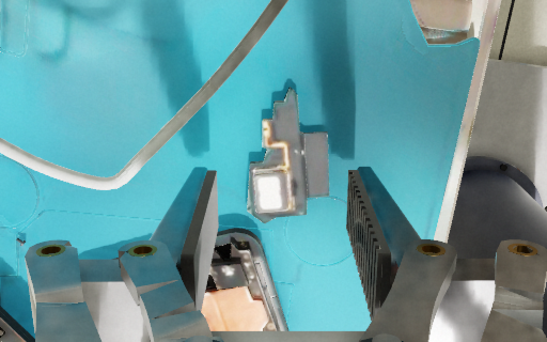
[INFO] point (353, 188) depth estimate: 0.19 m
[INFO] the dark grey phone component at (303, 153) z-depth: 0.22 m
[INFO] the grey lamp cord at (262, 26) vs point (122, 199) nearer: the grey lamp cord at (262, 26)
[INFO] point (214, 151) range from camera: 0.23 m
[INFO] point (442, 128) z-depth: 0.22 m
